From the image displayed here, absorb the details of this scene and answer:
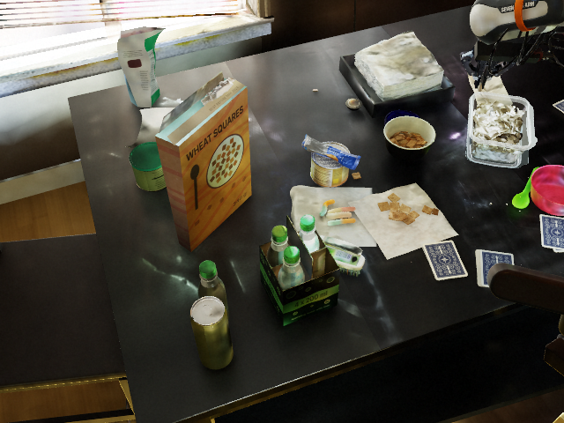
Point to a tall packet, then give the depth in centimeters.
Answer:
(133, 47), 137.9 centimeters

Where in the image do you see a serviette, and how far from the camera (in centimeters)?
(386, 237), 121.4 centimeters

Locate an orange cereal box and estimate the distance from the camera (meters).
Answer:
(218, 160), 1.114 meters

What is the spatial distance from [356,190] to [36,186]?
151.0 centimetres

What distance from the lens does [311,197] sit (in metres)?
1.29

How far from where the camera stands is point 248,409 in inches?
50.77

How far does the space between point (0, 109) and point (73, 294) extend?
0.92 m

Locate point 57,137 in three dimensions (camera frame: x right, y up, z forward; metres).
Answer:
(-0.841, 0.279, 2.205)

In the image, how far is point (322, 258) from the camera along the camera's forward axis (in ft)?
3.56

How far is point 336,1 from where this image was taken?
2270mm

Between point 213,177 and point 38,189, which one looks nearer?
point 213,177

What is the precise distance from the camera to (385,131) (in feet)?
4.42

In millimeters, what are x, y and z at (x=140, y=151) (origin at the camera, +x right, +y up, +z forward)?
(-311, 133, 1298)

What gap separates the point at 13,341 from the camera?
1379mm

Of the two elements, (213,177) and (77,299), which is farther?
(77,299)

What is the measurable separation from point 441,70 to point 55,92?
4.387 feet

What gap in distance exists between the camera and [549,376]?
52.69 inches

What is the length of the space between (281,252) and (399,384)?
49.9 cm

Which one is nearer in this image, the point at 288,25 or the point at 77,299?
the point at 77,299

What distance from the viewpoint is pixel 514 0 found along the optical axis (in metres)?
1.09
